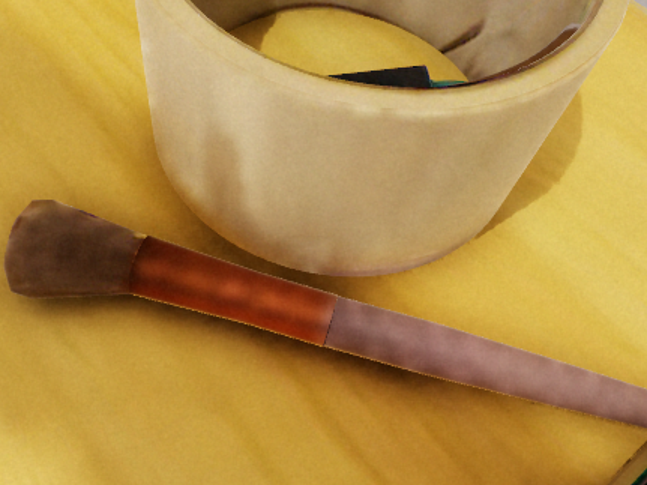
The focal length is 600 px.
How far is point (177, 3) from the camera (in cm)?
9.3
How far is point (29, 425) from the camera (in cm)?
11.1
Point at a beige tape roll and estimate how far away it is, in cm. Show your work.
Location: (397, 200)
Edge pixels: (150, 107), (565, 107)
Apparent span = 565 − 150 = 415 px
Actual span ≈ 7.3 cm
Depth = focal length × actual span / apparent span = 600 × 7.3 / 415 = 10.6 cm
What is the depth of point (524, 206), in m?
0.137
